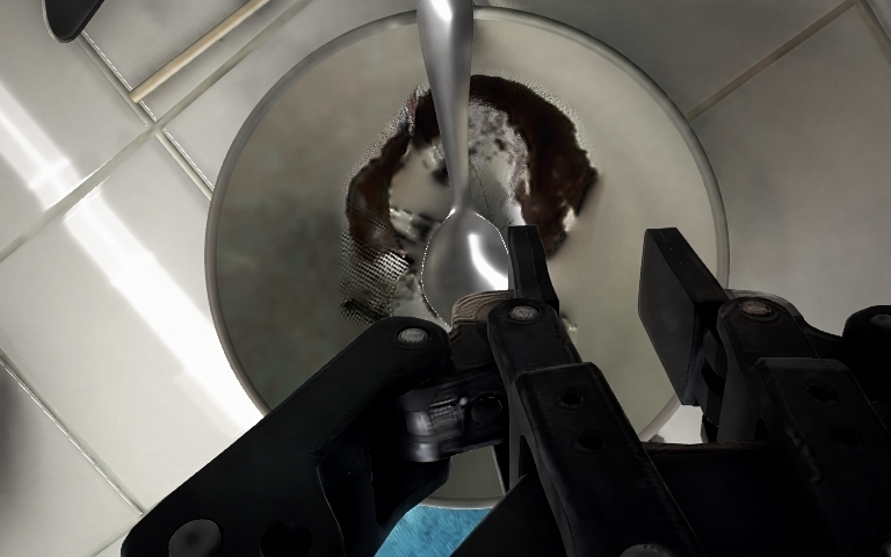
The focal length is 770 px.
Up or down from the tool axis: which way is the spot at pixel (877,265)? down
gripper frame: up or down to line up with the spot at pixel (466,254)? down
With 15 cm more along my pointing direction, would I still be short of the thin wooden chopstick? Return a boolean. False
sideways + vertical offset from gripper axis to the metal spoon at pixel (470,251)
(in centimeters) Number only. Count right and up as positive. -2.3, -3.5
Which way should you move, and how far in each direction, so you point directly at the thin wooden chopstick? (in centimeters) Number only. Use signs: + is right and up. -13.1, 1.9
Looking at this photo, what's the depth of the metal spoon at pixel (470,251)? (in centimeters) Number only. 26.5
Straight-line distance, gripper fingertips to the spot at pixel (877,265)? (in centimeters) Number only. 16.3
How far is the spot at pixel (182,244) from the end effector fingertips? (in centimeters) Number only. 17.1
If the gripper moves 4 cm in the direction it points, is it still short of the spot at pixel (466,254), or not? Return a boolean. True
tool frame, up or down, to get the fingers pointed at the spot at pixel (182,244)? down
